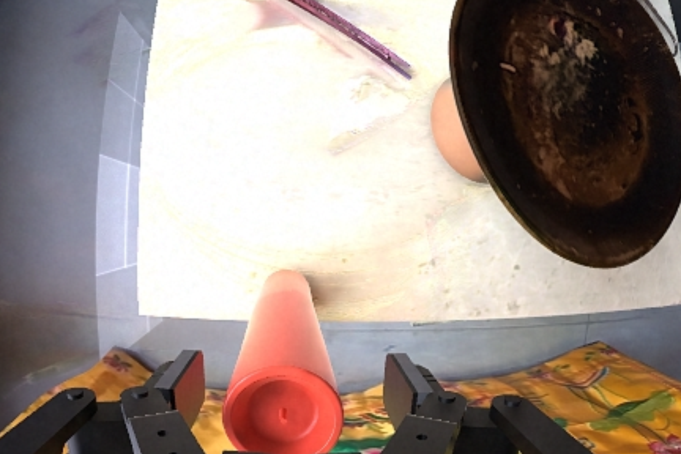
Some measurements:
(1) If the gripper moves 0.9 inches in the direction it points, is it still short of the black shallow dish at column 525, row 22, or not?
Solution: Yes.
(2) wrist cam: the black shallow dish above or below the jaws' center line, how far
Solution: Roughly 6.8 inches up.
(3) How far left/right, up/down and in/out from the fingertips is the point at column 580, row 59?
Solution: Approximately 6.7 inches right, 6.2 inches up and 2.0 inches forward.
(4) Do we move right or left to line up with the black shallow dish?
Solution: I'd say right.
